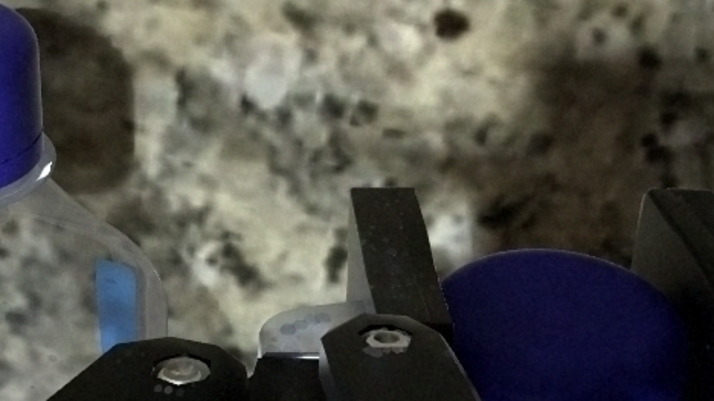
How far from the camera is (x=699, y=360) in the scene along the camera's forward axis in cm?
14.8

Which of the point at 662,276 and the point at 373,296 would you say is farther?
the point at 662,276

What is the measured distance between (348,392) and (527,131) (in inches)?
5.02

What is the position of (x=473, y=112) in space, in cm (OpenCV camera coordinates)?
(1.9, -1.5, 23.5)

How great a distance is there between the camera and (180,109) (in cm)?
23.7

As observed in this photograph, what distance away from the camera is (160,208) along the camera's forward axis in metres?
0.247

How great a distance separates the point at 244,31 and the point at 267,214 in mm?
35

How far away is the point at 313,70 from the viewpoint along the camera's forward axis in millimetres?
232

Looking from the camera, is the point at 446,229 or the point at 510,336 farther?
the point at 446,229

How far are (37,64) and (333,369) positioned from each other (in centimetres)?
9.8

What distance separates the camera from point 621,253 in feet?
0.811

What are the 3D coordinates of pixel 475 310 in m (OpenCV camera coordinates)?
(0.013, 0.012, 0.150)

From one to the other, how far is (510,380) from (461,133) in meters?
0.100

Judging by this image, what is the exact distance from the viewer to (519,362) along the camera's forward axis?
5.62 inches

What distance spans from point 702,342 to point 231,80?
0.359ft

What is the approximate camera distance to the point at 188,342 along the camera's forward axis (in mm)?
122

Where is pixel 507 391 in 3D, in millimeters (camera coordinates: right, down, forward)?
(15, 19, 141)

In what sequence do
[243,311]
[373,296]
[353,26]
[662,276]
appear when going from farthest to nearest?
1. [243,311]
2. [353,26]
3. [662,276]
4. [373,296]

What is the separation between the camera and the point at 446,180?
0.792 feet

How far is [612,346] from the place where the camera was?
0.478 feet

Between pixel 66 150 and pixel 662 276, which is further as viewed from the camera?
pixel 66 150

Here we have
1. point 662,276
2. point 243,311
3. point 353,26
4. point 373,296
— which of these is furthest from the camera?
point 243,311
